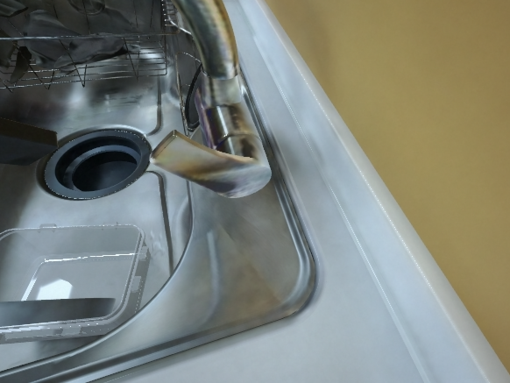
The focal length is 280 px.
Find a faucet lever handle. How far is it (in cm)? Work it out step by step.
Location: (230, 170)
Edge pixels: (149, 160), (269, 167)
Size in the image = √((269 - 149)² + (167 - 160)²) = 120 px
Physical size ≈ 8.8 cm
Distance = focal length × physical size / size in the image = 280 × 8.8 / 120 = 20.5 cm
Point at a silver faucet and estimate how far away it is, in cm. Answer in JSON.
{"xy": [213, 96], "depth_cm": 24.8}
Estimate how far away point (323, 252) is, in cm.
26.0
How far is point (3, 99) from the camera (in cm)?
58.0
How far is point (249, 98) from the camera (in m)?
0.41
